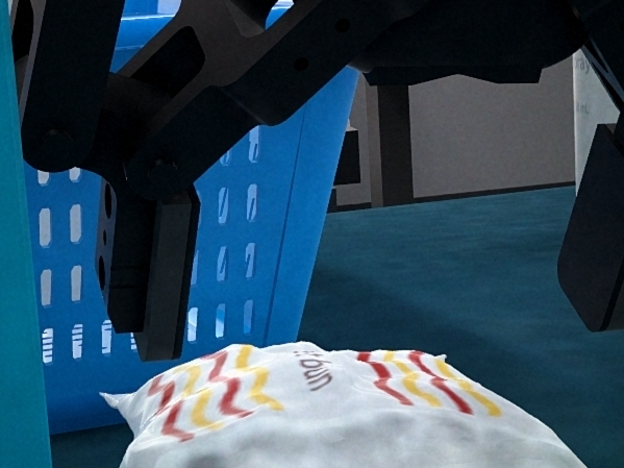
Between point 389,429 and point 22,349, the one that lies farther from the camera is point 389,429.
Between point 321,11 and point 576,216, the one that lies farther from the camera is point 576,216.
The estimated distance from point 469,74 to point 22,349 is 13.9 cm.
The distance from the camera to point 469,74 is 26.9 cm.
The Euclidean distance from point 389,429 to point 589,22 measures 8.9 cm.
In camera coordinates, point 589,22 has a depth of 26.1 cm.
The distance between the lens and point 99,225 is 28.6 cm.
